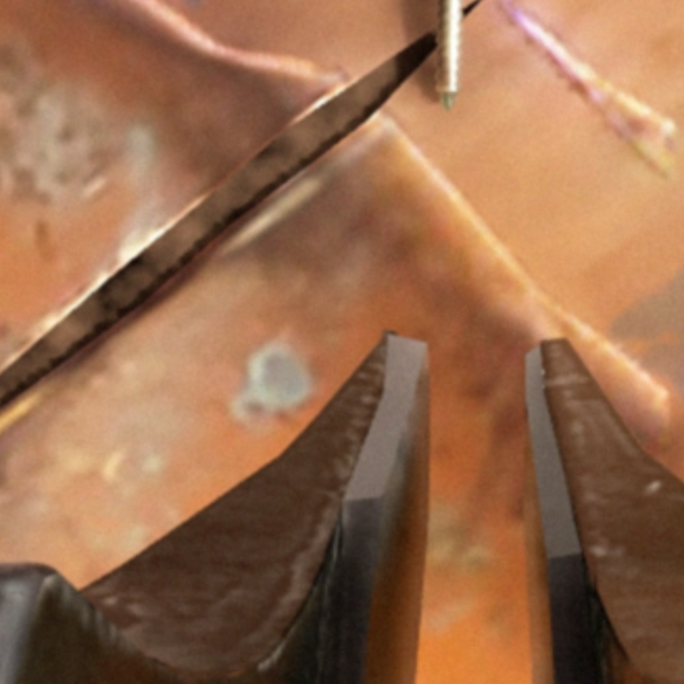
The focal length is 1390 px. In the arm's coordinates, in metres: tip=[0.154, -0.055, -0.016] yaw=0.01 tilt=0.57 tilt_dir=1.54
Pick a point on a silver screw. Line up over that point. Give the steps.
Silver screw: at (451, 34)
Going straight down, the gripper lands at: (466, 149)
Gap right in the picture ≈ -0.002 m
Gap up in the picture ≈ 0.018 m
Picture right, in the arm's axes = (cos(yaw), sin(yaw)) = (cos(0.01), sin(0.01)) = (1.000, 0.010)
Picture up, in the arm's axes = (-sin(yaw), cos(yaw)) = (-0.010, 1.000)
Move = gap right × picture right + gap up × picture up = -0.002 × (1.000, 0.010) + 0.018 × (-0.010, 1.000) = (-0.002, 0.018) m
New position = tip + move = (0.154, -0.055) + (-0.002, 0.018) = (0.152, -0.037) m
Length of the move = √((-0.002)² + 0.018²) = 0.018 m
Lined up to begin with (within 0.02 m)? 0.018 < 0.02, so yes
